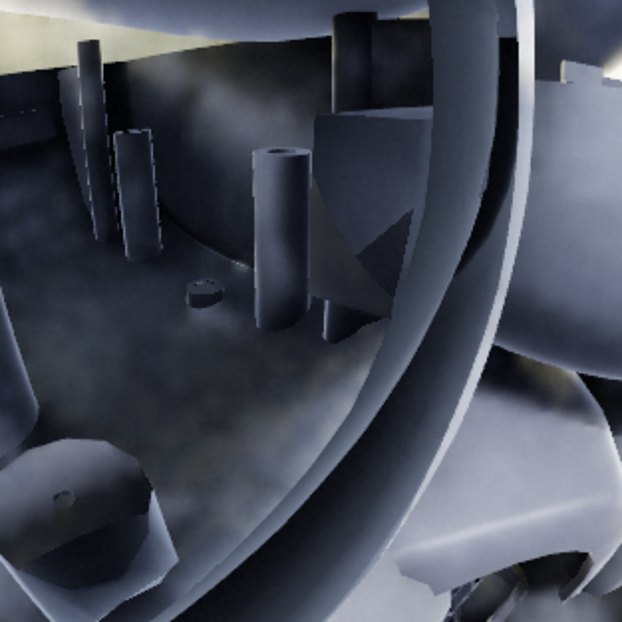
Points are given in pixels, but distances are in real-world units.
line length point (90, 155) to point (593, 555) ... 14 cm
line length point (193, 289) to point (219, 140) ... 3 cm
line length point (0, 225) to point (275, 364) ... 7 cm
camera range to point (193, 289) ... 7 cm
point (275, 364) compared to point (539, 446), nearer ... Point (275, 364)
point (0, 225) camera depth ... 8 cm
